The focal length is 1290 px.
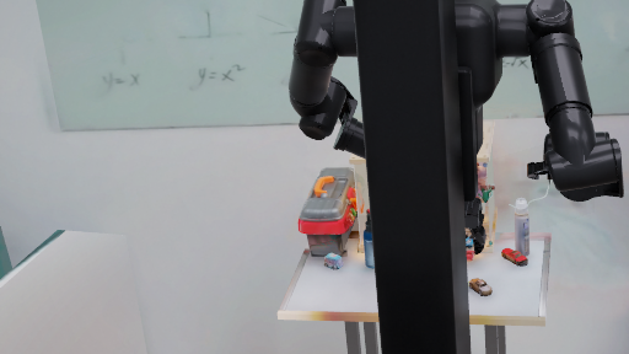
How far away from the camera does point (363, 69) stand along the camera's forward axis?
2.252 metres

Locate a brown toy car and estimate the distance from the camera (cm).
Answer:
(477, 288), 291.8 cm

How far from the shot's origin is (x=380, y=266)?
7.926 ft

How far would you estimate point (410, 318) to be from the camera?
2.447 meters

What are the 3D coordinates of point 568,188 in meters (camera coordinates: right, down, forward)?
(0.445, 0.020, 2.262)

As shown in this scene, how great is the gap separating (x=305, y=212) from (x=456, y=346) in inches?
29.07

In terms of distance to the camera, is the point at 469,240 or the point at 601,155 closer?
the point at 601,155

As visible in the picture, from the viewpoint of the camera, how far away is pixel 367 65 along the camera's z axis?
2.246m

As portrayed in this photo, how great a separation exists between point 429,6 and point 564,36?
32.7 cm

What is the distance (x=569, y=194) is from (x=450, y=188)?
0.219 metres

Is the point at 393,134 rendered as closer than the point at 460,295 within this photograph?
Yes

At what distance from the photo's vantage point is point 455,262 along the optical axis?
7.917ft

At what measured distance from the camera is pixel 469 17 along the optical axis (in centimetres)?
236.1

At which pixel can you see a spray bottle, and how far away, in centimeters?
[519, 232], 303.1 centimeters

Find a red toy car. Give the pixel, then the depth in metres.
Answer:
(507,253), 3.044 metres

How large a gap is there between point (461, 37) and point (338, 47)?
10.39 inches

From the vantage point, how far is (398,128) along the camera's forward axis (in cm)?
228.2

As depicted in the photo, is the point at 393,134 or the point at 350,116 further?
the point at 350,116

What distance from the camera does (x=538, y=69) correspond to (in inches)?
92.61

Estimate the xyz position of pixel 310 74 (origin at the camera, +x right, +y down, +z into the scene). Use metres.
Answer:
(-0.009, -0.209, 2.626)
